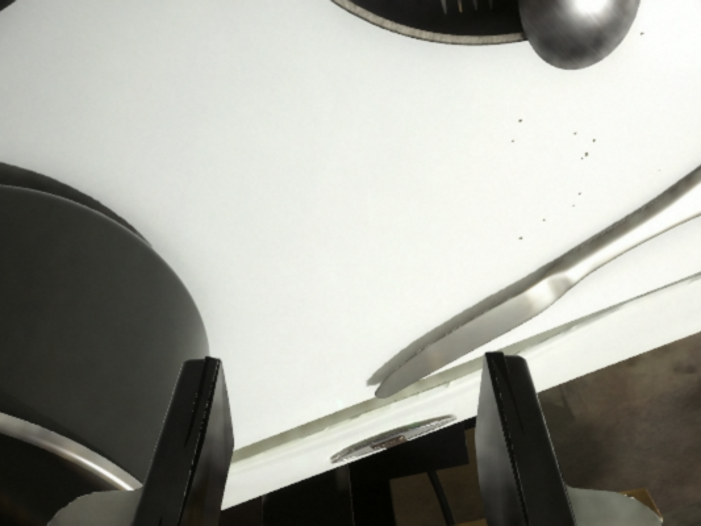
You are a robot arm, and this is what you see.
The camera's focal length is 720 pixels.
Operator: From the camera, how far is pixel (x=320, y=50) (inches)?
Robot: 11.4in
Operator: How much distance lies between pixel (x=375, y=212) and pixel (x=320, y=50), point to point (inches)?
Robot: 3.2in
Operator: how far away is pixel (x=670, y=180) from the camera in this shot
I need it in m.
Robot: 0.339m
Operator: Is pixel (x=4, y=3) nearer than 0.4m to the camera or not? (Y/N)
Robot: Y
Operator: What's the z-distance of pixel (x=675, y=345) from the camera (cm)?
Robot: 167.9cm
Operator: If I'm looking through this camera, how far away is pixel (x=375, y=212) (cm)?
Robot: 33.5cm
